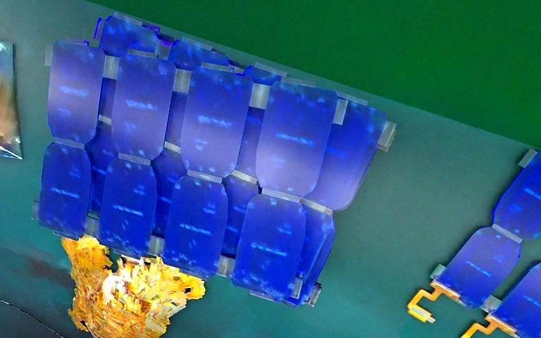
The camera sees the blue board panel at <472, 288> at a depth of 15.7 cm.
The camera sees the spot at <175, 317> at a depth of 19.8 cm.
The camera sees the spot at <476, 283> at a depth of 15.6 cm.
The camera sees the spot at <425, 44> at a depth of 15.0 cm.
The camera sees the spot at <56, 33> at a depth of 18.9 cm.
The camera sees the spot at <209, 239> at a depth of 12.5 cm.
